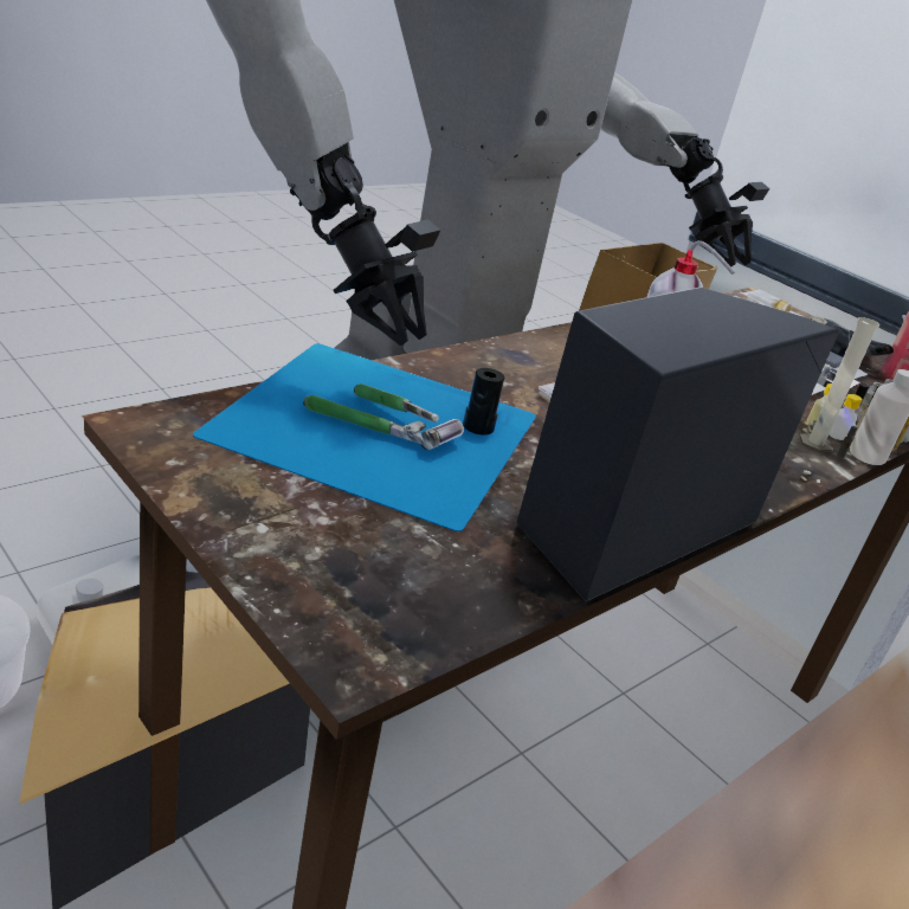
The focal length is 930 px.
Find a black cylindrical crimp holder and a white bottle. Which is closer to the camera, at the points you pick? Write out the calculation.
Black cylindrical crimp holder: pixel (484, 382), depth ≈ 120.3 cm
White bottle: pixel (890, 419), depth ≈ 133.7 cm
Depths: 120.3 < 133.7
Closer to the camera: black cylindrical crimp holder
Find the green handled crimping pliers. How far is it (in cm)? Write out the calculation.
Pixel: (322, 407)
Opposite edges: (324, 414), (456, 436)
Size in pixels = √((456 - 324)² + (436 - 414)²) = 134 px
Physical size ≈ 17.4 cm
Distance from the camera = focal length × physical size / size in pixels = 930 × 17.4 / 134 = 120.8 cm
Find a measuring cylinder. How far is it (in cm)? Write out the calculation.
Pixel: (831, 411)
Opposite edges: (813, 449), (862, 317)
Size in pixels = √((862 - 813)² + (449 - 317)²) = 141 px
Physical size ≈ 20.7 cm
Distance from the camera = focal length × physical size / size in pixels = 930 × 20.7 / 141 = 136.5 cm
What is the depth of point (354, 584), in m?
0.940
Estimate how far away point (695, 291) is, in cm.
106.0
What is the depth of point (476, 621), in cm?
92.5
